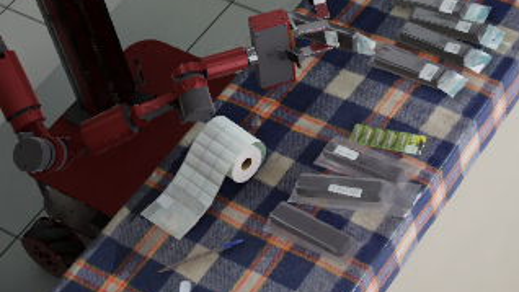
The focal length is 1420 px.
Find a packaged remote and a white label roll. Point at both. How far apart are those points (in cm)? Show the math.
Packaged remote: pixel (428, 18), depth ≈ 303.7 cm
White label roll: pixel (214, 162), depth ≈ 276.7 cm
Gap in the image plane ≈ 49.9 cm
Depth gap = 303.7 − 276.7 = 27.0 cm
Straight-line distance = √(gap in the image plane² + depth gap²) = √(49.9² + 27.0²) = 56.7 cm
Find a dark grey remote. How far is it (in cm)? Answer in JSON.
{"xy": [314, 234], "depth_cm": 267.0}
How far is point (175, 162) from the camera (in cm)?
285.8
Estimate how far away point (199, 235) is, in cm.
272.4
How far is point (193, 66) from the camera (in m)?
2.80
